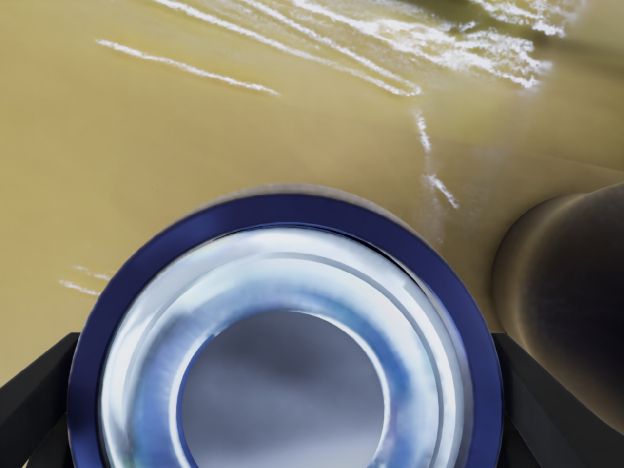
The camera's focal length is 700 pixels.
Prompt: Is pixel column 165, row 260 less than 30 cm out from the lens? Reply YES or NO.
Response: YES

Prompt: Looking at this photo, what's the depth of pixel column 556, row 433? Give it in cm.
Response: 9.9

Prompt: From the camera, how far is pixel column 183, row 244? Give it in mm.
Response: 113

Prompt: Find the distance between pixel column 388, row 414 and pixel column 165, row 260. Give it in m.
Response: 0.044

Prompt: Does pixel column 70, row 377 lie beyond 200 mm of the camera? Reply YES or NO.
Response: NO

